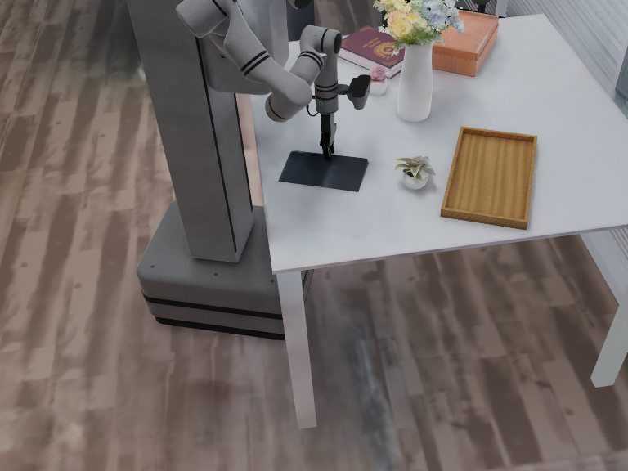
Which is the more distant of the small pink plant @ (381,83) and the wooden tray @ (459,213)? Answer in a sentence.
Of the pair the small pink plant @ (381,83) and the wooden tray @ (459,213), the one farther out is the small pink plant.

Which is the more distant of pixel (248,185) and the white vase @ (414,99)? Answer in a sentence.
Of the pair pixel (248,185) and the white vase @ (414,99), the one farther out is pixel (248,185).

Nearer to camera: pixel (410,39), or pixel (243,33)? Answer in a sentence.
Between pixel (410,39) and pixel (243,33), the one more in the foreground is pixel (243,33).

Depth reading at the small potted plant @ (413,174) (metres)? Answer in a sentence.
Seen from the camera, the small potted plant @ (413,174) lies at a depth of 1.68 m.

How far off is the wooden tray @ (459,213) from the white vase @ (414,99) (metres)? Answer in a sentence.
Measured point to point, the white vase @ (414,99) and the wooden tray @ (459,213) are 0.41 m apart.

Say which is nearer to the lens: pixel (237,311) or pixel (441,3). Answer in a sentence.
Between pixel (237,311) and pixel (441,3), the one closer to the camera is pixel (441,3).

